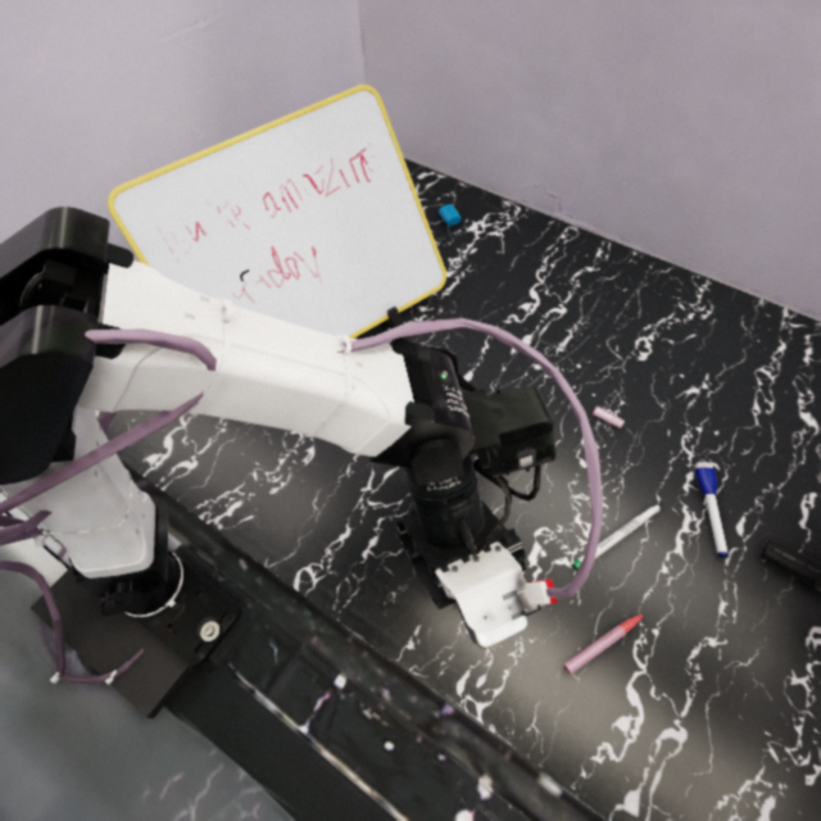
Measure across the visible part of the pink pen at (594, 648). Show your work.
Actual size ≈ 10.0 cm
Opposite edges: (565, 670), (641, 615)
Apparent size = √((641 - 565)² + (670 - 615)²) = 94 px
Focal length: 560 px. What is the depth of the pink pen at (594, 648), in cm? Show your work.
Depth = focal length · actual size / apparent size = 560 · 10.0 / 94 = 59.6 cm
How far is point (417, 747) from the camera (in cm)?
53.7
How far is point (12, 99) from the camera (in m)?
0.549
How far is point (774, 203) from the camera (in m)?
0.713
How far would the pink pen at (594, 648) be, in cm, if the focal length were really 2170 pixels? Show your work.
Depth = focal length · actual size / apparent size = 2170 · 10.0 / 94 = 230.9 cm
